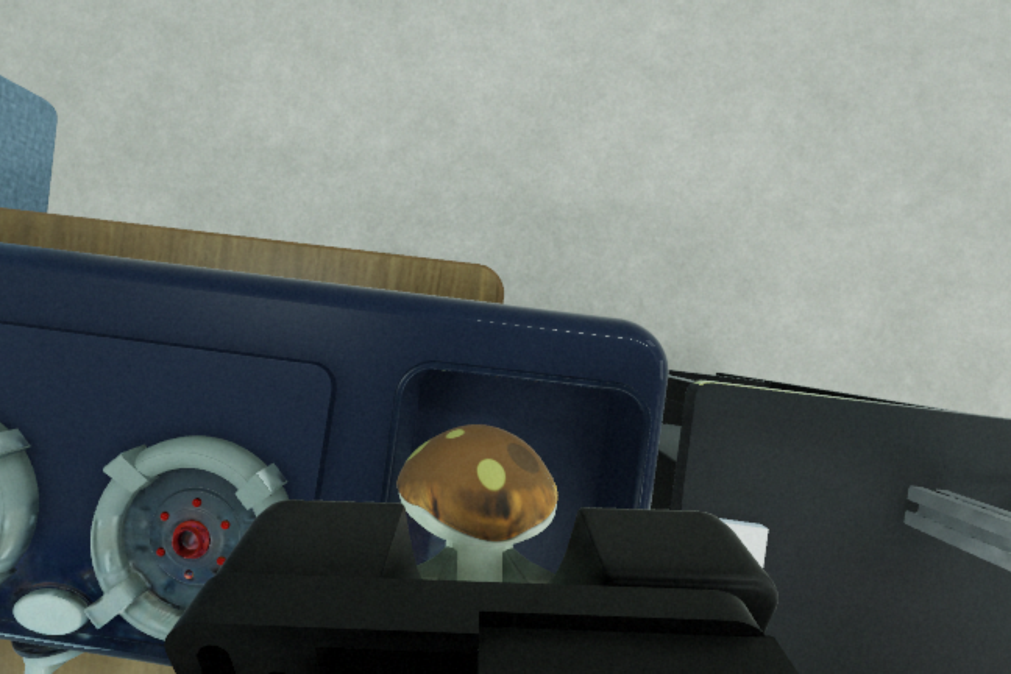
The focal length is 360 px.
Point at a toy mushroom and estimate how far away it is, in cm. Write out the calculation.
Location: (454, 490)
Edges: (436, 435), (517, 542)
Span in the image = sqrt((517 - 436)**2 + (542 - 435)**2) = 134 px
Actual span ~ 4.2 cm
Distance = focal length * actual span / span in the image = 360 * 4.2 / 134 = 11.3 cm
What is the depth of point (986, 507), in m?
0.164
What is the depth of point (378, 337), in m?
0.145
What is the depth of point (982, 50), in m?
0.811
